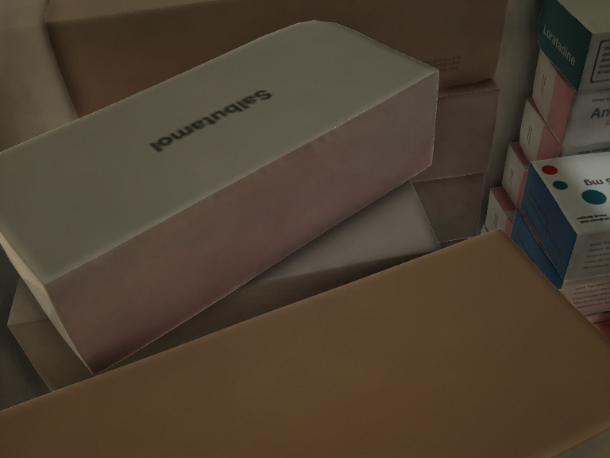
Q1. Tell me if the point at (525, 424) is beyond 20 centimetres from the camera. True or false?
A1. False.

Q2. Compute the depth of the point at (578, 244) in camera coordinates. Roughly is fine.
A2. 34 centimetres from the camera.

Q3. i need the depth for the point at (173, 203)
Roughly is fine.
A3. I'd estimate 15 centimetres.

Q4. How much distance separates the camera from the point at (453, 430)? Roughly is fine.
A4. It's roughly 13 centimetres from the lens.

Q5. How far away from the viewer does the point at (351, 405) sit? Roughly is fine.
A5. Estimated at 14 centimetres.

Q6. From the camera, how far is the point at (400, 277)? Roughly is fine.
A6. Somewhere near 16 centimetres.

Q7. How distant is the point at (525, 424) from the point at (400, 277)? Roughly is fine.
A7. I get 5 centimetres.

